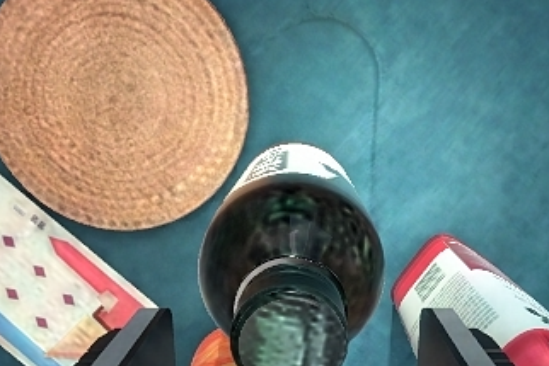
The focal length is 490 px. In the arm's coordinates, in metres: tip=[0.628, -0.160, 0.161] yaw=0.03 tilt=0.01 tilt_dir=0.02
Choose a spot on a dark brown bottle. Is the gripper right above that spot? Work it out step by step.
Dark brown bottle: pixel (309, 217)
Spot straight below the gripper: (297, 199)
Offset right in the image ≈ 0.005 m
Offset up in the image ≈ 0.025 m (measured parallel to the ground, though from here the point appears below the landing spot)
Image right, in the arm's axes = (cos(yaw), sin(yaw)) = (cos(0.03), sin(0.03)) = (1.000, 0.030)
Image up, in the arm's axes = (-sin(yaw), cos(yaw)) = (-0.030, 1.000)
Move = offset right × image right + offset up × image up = 0.005 × (1.000, 0.030) + 0.025 × (-0.030, 1.000) = (0.004, 0.025) m
Goal = tip + move = (0.628, -0.160) + (0.004, 0.025) = (0.632, -0.135) m
Distance to move = √(0.004² + 0.025²) = 0.025 m
Lined up (within 0.02 m)? 0.025 ≥ 0.02, so no
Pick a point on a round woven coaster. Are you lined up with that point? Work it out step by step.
Round woven coaster: pixel (145, 137)
Spot straight below the gripper: (297, 199)
Offset right in the image ≈ -0.089 m
Offset up in the image ≈ 0.038 m
Image right, in the arm's axes = (cos(yaw), sin(yaw)) = (cos(0.03), sin(0.03)) = (1.000, 0.030)
Image up, in the arm's axes = (-sin(yaw), cos(yaw)) = (-0.030, 1.000)
Move = offset right × image right + offset up × image up = -0.089 × (1.000, 0.030) + 0.038 × (-0.030, 1.000) = (-0.090, 0.035) m
Goal = tip + move = (0.628, -0.160) + (-0.090, 0.035) = (0.538, -0.125) m
Distance to move = √((-0.090)² + 0.035²) = 0.097 m
Lined up (within 0.02 m)? 0.097 ≥ 0.02, so no
